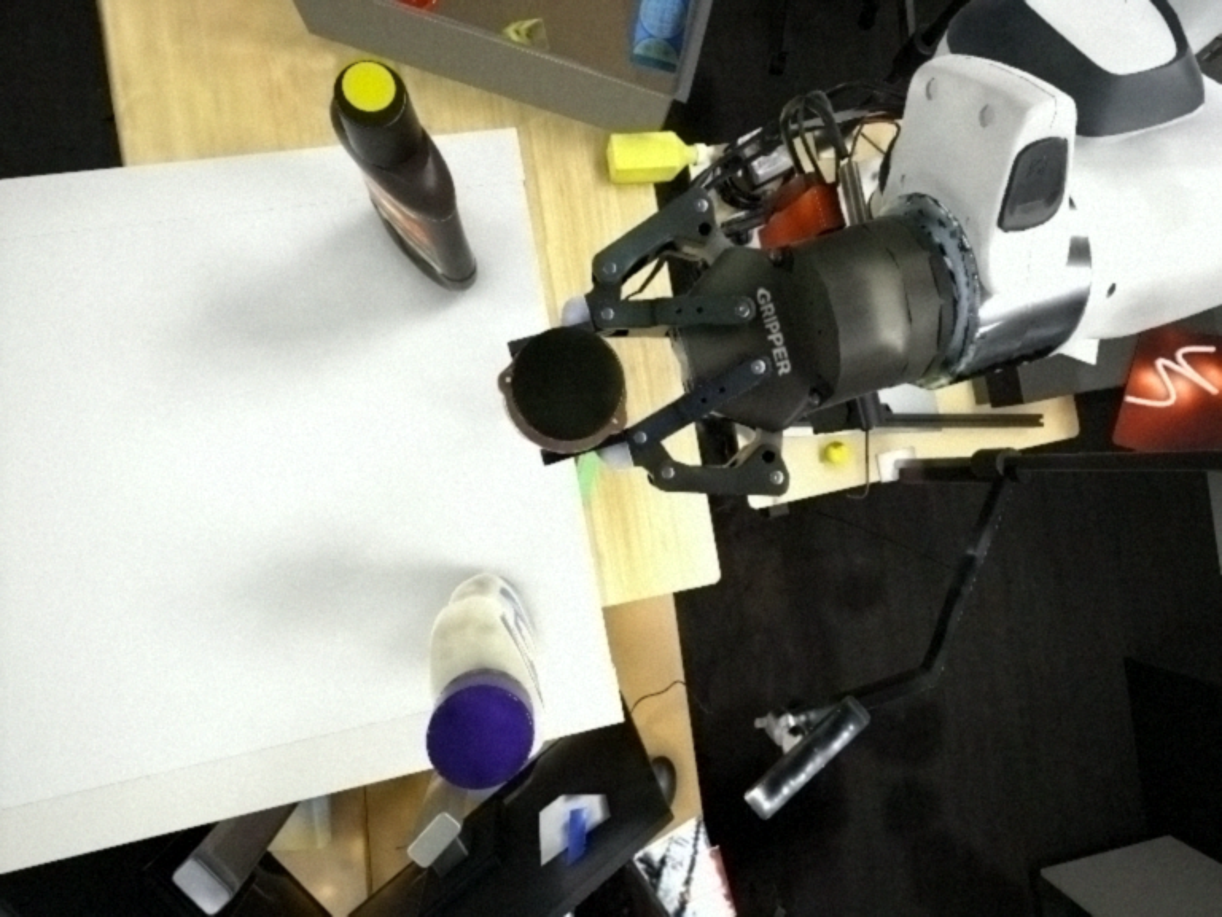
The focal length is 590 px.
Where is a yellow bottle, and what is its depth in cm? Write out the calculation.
Pixel: (672, 150)
Edge pixels: (608, 160), (706, 154)
Span in the image = √((706 − 608)² + (160 − 154)²) = 98 px
Real span ≈ 13.6 cm
Depth = focal length × real span ÷ span in the image = 590 × 13.6 ÷ 98 = 81.9 cm
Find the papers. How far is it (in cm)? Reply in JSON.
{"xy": [710, 905], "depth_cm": 112.3}
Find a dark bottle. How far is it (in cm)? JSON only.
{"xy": [408, 199], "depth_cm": 27.1}
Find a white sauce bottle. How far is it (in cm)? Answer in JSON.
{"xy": [486, 634], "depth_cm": 26.3}
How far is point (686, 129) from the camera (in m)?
1.922
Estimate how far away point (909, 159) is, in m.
0.244
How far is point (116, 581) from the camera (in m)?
0.360
